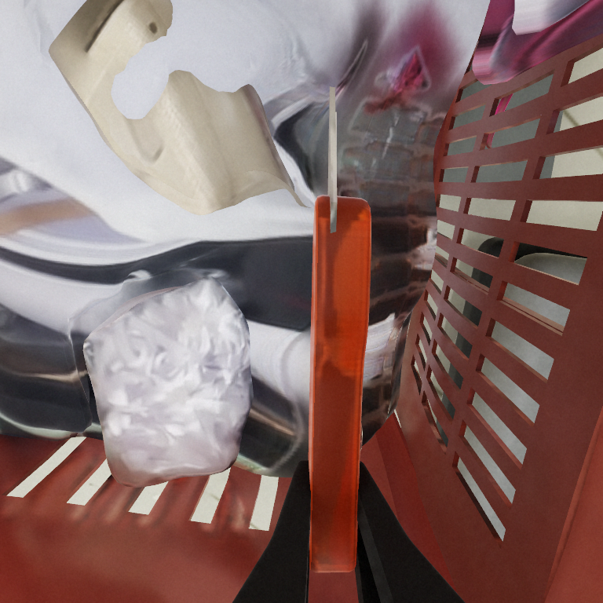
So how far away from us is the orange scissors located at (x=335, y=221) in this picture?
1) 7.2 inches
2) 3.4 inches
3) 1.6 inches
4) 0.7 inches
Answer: 2
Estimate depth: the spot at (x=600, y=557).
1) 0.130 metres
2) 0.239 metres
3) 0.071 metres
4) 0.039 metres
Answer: 1
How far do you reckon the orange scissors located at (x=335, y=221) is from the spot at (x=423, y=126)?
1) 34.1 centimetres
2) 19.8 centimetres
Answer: 2
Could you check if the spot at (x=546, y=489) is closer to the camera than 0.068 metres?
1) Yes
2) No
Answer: 2
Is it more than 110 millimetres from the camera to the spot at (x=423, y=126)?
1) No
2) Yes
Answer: 2
